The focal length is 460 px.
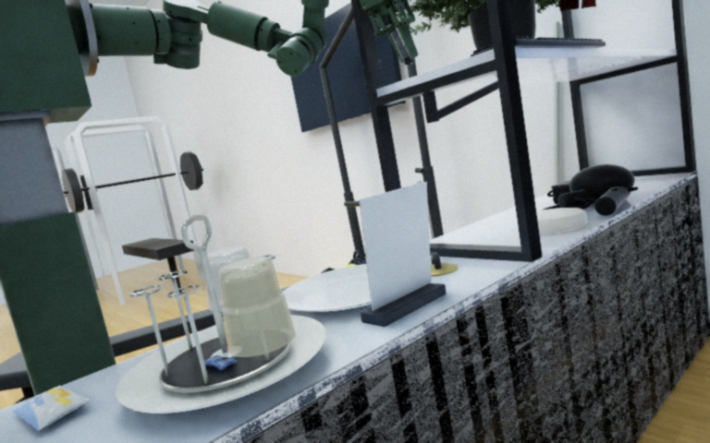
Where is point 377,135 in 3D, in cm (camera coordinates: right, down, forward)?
(5.5, -20.9, 110.9)

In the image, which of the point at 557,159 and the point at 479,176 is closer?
the point at 557,159

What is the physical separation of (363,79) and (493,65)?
1.810 meters

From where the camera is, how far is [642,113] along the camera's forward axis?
5.382ft

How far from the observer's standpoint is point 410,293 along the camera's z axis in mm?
770

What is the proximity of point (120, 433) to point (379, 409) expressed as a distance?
31.6cm

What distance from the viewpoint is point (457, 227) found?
94.06 inches

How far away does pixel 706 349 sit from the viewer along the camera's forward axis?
1.560 meters

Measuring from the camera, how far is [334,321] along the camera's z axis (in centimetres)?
75.7

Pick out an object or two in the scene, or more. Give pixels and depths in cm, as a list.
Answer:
- translucent beige cup (246, 279): 54.0 cm
- wafer snack packet (56, 401): 60.3 cm
- metal cup rack (189, 377): 58.1 cm
- black keyboard (589, 45): 104.6 cm
- off-white disc (569, 215): 106.7 cm
- sign stand (405, 276): 75.5 cm

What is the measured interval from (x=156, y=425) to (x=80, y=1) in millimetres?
837

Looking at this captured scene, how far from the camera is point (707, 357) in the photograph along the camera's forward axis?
4.957ft

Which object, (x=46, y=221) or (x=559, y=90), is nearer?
(x=46, y=221)

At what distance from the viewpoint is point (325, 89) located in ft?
8.465

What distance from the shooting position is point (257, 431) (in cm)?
51.0

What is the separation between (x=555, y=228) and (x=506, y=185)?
1.096 meters

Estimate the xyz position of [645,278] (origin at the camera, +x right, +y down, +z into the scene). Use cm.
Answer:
(78.7, 15.4, 124.4)

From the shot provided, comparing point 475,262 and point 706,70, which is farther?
point 706,70
